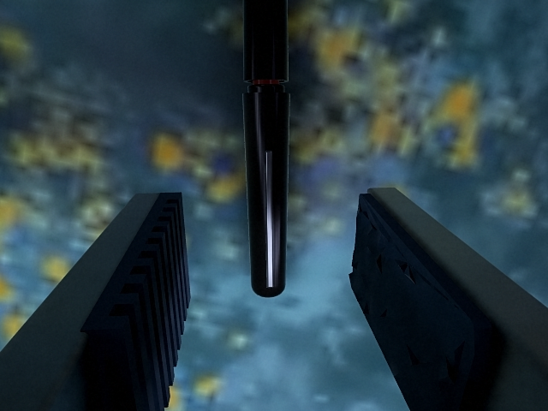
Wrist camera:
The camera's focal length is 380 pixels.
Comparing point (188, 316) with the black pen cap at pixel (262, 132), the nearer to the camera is the black pen cap at pixel (262, 132).
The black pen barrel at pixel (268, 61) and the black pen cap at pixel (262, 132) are 17 millimeters apart.
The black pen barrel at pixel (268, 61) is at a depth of 93 millimeters.
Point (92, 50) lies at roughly 100 millimeters from the camera.
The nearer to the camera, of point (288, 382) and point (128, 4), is point (128, 4).
